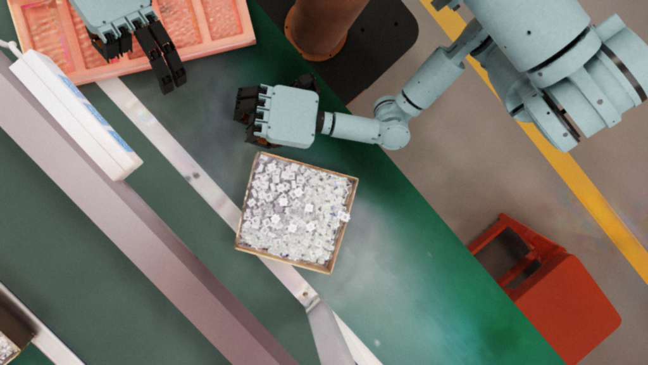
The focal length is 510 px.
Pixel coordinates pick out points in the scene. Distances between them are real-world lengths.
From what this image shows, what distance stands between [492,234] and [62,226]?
141.9 cm

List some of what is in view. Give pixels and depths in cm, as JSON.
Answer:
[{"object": "red stool", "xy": [548, 305], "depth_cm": 150.2}, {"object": "cardboard box", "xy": [308, 265], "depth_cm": 105.3}, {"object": "grey upright post", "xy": [329, 332], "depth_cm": 89.1}]

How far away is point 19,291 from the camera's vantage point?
105.1 cm

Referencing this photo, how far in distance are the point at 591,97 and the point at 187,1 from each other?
30.34 inches

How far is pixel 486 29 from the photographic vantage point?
662 mm

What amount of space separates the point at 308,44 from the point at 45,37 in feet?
2.185

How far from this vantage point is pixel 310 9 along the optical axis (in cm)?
114.1

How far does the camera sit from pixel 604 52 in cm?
63.2

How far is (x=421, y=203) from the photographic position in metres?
1.136

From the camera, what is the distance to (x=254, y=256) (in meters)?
1.106

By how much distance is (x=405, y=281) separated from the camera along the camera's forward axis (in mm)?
1142

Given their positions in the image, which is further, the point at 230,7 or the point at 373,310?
the point at 373,310

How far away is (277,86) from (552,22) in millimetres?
504

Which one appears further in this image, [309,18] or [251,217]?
[309,18]

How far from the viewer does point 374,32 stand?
5.167 feet

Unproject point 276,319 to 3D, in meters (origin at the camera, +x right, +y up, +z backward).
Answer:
(-0.103, -0.298, -1.120)

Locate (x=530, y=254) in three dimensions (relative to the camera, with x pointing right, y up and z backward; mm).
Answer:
(656, -228, -1628)

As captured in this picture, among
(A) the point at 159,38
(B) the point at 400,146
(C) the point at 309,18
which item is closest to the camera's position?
(A) the point at 159,38
